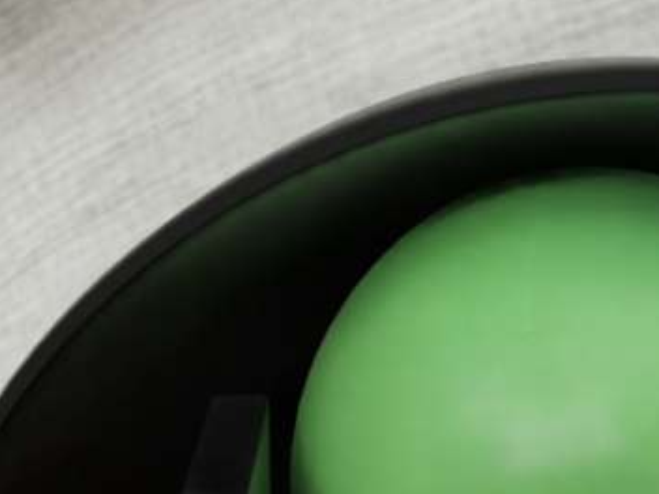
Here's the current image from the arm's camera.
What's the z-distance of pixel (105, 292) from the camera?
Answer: Approximately 13.8 cm
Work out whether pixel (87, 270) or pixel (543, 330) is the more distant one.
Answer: Pixel (87, 270)
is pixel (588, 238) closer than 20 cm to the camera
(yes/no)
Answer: Yes
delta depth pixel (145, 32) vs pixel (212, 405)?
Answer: Approximately 7.1 cm
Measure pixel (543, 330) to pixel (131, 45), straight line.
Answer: Approximately 11.7 cm
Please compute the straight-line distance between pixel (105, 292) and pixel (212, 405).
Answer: Approximately 2.3 cm
